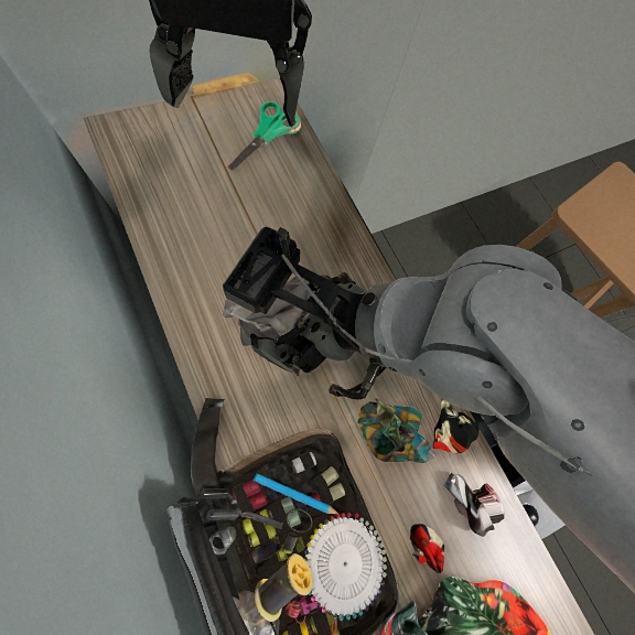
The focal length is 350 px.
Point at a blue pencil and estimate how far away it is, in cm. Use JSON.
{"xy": [271, 483], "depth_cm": 35.5}
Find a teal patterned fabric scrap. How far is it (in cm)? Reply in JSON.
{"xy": [400, 429], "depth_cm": 39.9}
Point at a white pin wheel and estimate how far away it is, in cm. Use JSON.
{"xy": [341, 567], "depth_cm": 34.1}
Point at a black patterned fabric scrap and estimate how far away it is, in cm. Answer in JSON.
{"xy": [456, 429], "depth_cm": 39.4}
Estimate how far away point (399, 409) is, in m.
0.426
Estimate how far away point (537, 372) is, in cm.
18.2
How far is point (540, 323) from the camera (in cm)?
19.0
